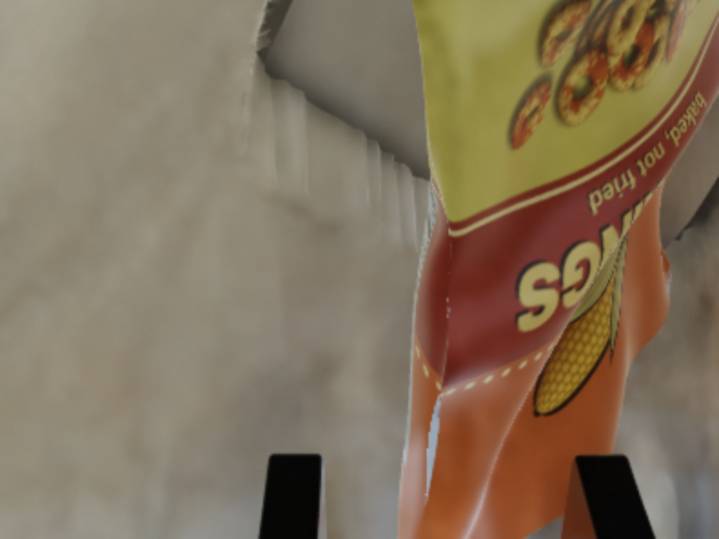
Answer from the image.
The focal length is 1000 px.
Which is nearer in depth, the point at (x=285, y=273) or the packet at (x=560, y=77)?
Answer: The packet at (x=560, y=77)
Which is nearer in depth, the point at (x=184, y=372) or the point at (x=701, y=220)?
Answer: The point at (x=184, y=372)
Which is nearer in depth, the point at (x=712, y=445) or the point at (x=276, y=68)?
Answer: The point at (x=712, y=445)
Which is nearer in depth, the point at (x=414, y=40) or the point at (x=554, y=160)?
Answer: The point at (x=554, y=160)
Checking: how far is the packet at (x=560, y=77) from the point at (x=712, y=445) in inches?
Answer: Approx. 4.3 in
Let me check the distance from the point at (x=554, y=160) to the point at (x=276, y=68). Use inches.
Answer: Approx. 4.6 in
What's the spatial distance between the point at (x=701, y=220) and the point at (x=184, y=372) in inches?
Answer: Approx. 4.9 in
